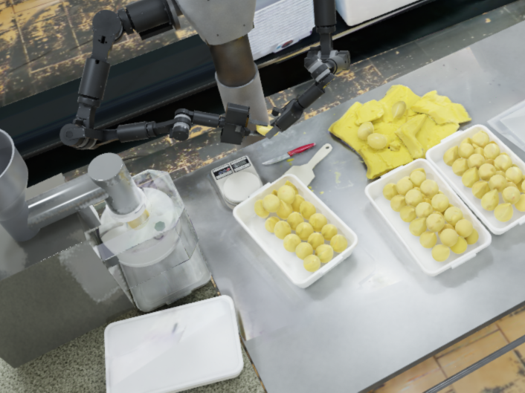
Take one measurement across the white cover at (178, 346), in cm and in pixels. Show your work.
Physical size ≈ 42.1 cm
Edges: (105, 365), (238, 332)
Apparent size = √((238 − 105)² + (365 − 332)²) = 137 px
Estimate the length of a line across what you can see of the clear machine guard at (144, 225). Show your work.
Physical size ≈ 28.9 cm
Edges: (98, 249), (185, 205)
Apparent size = √((185 − 98)² + (249 − 205)²) = 97 px
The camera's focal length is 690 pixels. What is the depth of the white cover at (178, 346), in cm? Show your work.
Depth = focal length × physical size ÷ apparent size = 690 × 42.1 ÷ 137 = 212.0 cm
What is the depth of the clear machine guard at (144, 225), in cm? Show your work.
Depth = focal length × physical size ÷ apparent size = 690 × 28.9 ÷ 97 = 205.6 cm
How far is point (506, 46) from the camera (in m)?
2.882
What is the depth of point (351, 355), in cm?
215.2
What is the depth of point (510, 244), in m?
2.331
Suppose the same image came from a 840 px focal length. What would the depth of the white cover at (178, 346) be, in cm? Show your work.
Depth = focal length × physical size ÷ apparent size = 840 × 42.1 ÷ 137 = 258.1 cm
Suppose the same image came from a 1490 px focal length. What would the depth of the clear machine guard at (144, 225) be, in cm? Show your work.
Depth = focal length × physical size ÷ apparent size = 1490 × 28.9 ÷ 97 = 443.9 cm
